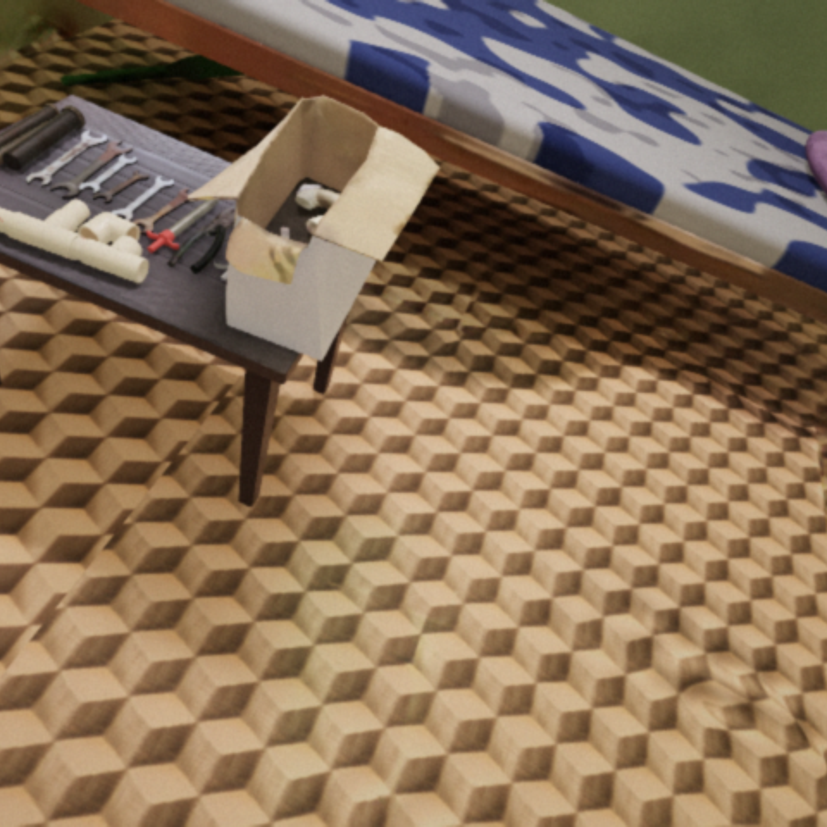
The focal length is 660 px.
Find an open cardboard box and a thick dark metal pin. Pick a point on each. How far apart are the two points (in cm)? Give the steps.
Open cardboard box: pixel (364, 154), depth: about 105.7 cm
Thick dark metal pin: pixel (33, 142), depth: about 106.6 cm
Offset across the image: about 53.3 cm
Depth offset = 106.6 - 105.7 = 0.9 cm
Distance = sqrt(offset across the image^2 + depth offset^2) = sqrt(53.3^2 + 0.9^2) = 53.3 cm
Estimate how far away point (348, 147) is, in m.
1.058
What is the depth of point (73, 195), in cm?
104.9
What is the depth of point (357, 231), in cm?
85.4
